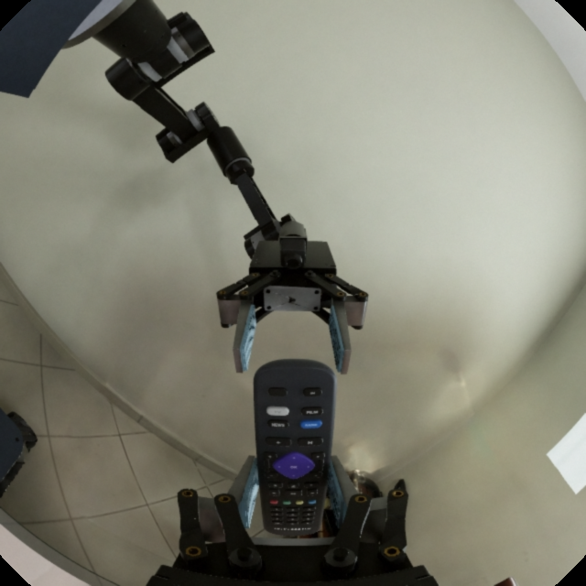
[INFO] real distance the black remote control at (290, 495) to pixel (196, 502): 9.0cm
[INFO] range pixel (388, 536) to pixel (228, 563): 6.6cm
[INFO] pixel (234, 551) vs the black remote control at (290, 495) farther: the black remote control at (290, 495)
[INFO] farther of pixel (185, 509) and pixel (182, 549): pixel (185, 509)
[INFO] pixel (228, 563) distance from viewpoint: 6.5cm
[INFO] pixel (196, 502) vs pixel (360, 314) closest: pixel (196, 502)
